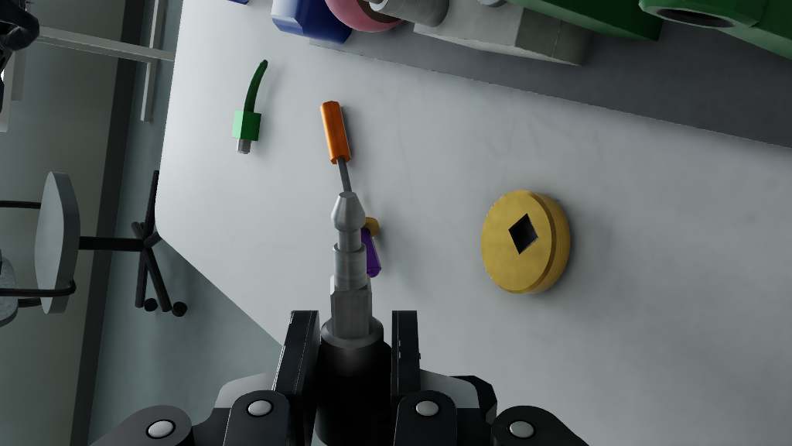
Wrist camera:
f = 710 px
what is distance of the gold disc @ (x=506, y=231) to the camera
Reply in plain English. The photo places the gold disc @ (x=506, y=231) at a depth of 33.1 cm.
closest to fingertips? the green connector @ (x=244, y=119) / the orange hexagonal rod @ (x=339, y=140)
Reply in plain English. Considering the green connector @ (x=244, y=119) and the orange hexagonal rod @ (x=339, y=140), the one nearest the gripper tips turns out to be the orange hexagonal rod.
How far left or right should I steer the arm to line up with the gold disc @ (x=506, y=231)? Reply in plain English. The left/right gap between the gripper fingers and the gold disc @ (x=506, y=231) measures 6.3 cm to the right.
